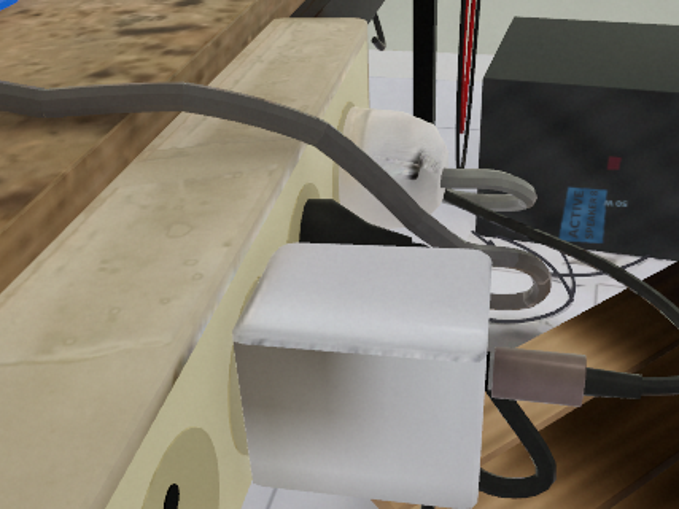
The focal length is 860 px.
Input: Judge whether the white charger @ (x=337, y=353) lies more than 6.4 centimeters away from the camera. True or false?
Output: True.
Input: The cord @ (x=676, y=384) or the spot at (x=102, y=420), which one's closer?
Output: The spot at (x=102, y=420).
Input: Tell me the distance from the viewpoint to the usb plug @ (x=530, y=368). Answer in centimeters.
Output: 15.5 centimeters.
